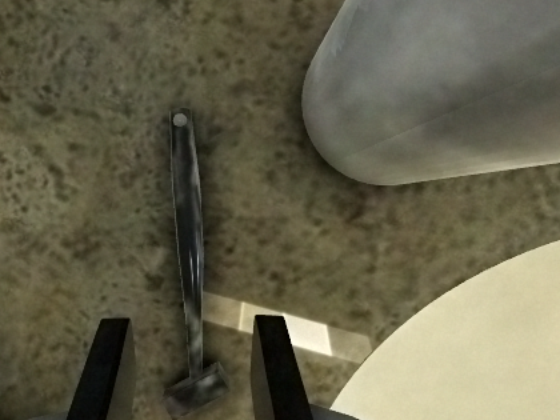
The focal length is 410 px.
what is distance of the dark grey razor seen at x=214, y=380 to the camera
Report lengths in mm. Answer: Approximately 170 mm.
depth of point x=530, y=382
Report lengths in mm. Answer: Point x=530, y=382 sits about 367 mm away.
How far is point x=182, y=339 from where the picture was taken (mm)? Answer: About 180 mm from the camera.
Compute the norm of the vector from point x=530, y=382 to the dark grey razor seen at x=214, y=380. Report lengths in mm. Answer: 300 mm
From the camera, how far is point x=494, y=387 (mm)? Answer: Looks like 364 mm.
